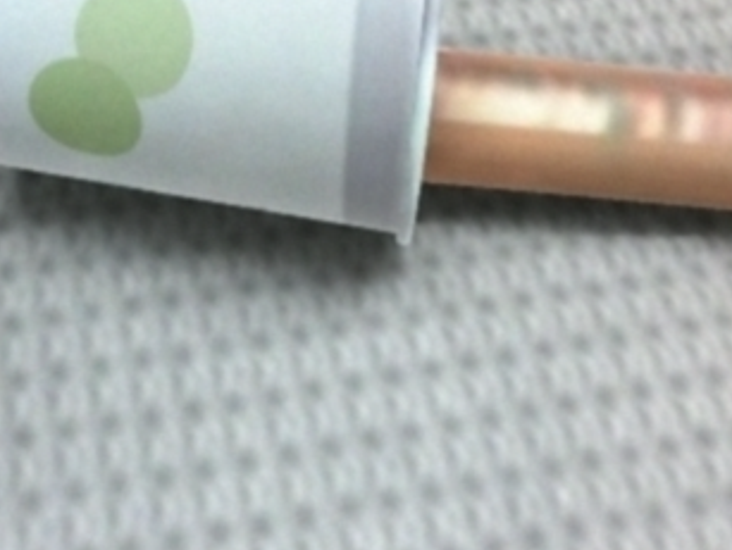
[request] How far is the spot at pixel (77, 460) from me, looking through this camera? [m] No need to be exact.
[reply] 0.17 metres, roughly.
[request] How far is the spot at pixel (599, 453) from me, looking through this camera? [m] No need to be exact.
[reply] 0.18 metres, roughly.
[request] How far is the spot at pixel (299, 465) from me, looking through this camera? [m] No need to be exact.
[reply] 0.17 metres, roughly.
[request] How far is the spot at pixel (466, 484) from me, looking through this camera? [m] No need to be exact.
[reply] 0.18 metres, roughly.
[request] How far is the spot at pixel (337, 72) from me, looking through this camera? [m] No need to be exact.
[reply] 0.15 metres, roughly.
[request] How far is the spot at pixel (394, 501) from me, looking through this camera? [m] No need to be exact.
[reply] 0.17 metres, roughly.
